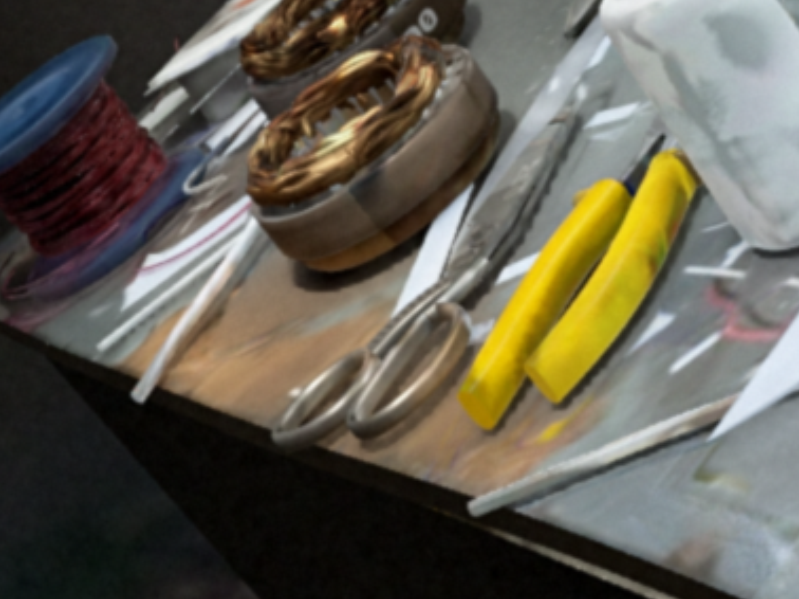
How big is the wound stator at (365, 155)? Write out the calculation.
Physical size ≈ 13.3 cm
Opposite edges: (264, 232), (481, 69)
Apparent size = √((481 - 264)² + (232 - 69)²) = 271 px
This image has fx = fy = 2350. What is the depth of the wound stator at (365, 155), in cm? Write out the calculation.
Depth = focal length · physical size / apparent size = 2350 · 13.3 / 271 = 115.3 cm
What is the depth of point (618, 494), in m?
0.819
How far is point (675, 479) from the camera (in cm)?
80.1
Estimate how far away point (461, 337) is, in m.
0.986
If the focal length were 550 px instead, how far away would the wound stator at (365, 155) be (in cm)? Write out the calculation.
Depth = focal length · physical size / apparent size = 550 · 13.3 / 271 = 27.0 cm
